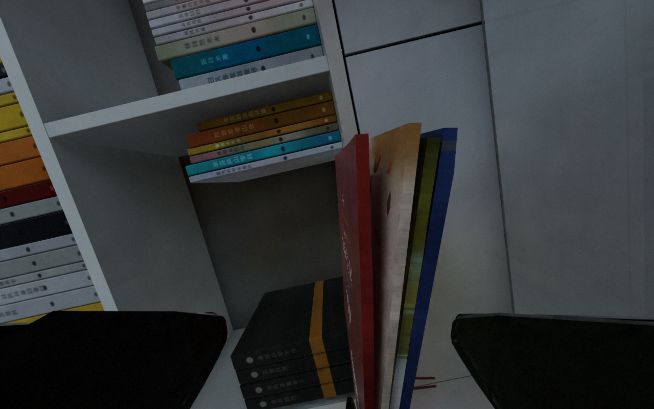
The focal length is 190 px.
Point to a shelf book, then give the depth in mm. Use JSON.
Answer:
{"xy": [300, 330], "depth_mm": 299}

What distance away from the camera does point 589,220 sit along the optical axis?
17.1cm

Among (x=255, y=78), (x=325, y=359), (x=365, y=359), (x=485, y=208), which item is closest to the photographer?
(x=365, y=359)

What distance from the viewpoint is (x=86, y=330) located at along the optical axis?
0.104 ft

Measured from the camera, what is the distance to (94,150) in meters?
0.289

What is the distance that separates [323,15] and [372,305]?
12.06 inches

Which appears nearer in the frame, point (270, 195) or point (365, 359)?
point (365, 359)

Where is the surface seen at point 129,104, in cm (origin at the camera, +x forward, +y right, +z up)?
(23.8, -24.7, 12.5)

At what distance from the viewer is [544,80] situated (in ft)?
0.595

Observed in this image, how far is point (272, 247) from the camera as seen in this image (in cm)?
48.5

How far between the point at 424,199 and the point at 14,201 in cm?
50.5

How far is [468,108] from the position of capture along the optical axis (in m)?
0.240

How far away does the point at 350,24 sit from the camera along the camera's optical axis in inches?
8.95

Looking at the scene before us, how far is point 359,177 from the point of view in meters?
0.083

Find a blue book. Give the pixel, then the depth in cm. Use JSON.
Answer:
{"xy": [446, 160], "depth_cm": 7.2}

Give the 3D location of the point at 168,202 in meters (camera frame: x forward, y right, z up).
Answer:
(0.399, -0.333, 0.004)

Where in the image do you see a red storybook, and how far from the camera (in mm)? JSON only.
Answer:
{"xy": [356, 178], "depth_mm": 83}

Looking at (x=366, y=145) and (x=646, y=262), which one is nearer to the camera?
(x=366, y=145)

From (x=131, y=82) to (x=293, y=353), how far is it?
1.901 ft

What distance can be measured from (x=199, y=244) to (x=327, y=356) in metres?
0.379
